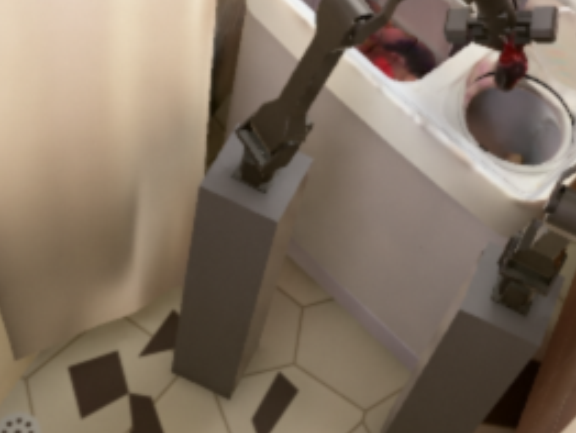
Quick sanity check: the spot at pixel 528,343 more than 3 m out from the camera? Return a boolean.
False
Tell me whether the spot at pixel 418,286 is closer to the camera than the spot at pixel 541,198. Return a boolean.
False
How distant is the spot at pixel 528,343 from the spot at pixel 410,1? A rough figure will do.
Roughly 0.9 m.
